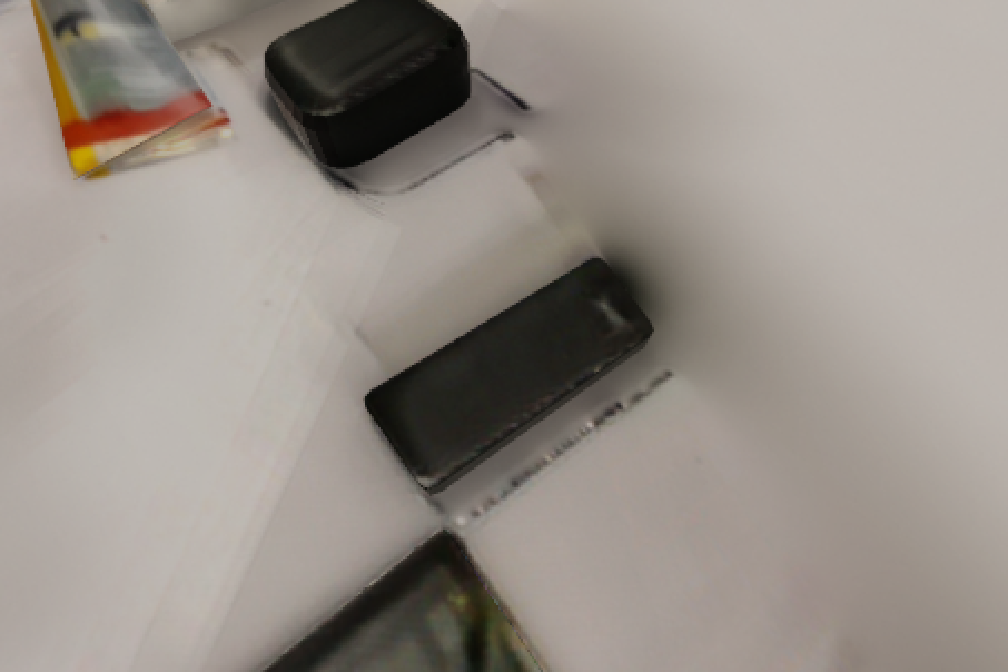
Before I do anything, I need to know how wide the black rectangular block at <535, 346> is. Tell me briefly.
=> I'd put it at 0.028 metres.
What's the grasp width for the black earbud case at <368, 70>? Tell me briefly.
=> Probably around 0.061 metres.
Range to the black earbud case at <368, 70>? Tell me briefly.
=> The depth is 0.150 metres.
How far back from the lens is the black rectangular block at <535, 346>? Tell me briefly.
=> I'd estimate 0.126 metres.
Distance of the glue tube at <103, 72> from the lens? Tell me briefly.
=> Its depth is about 0.162 metres.
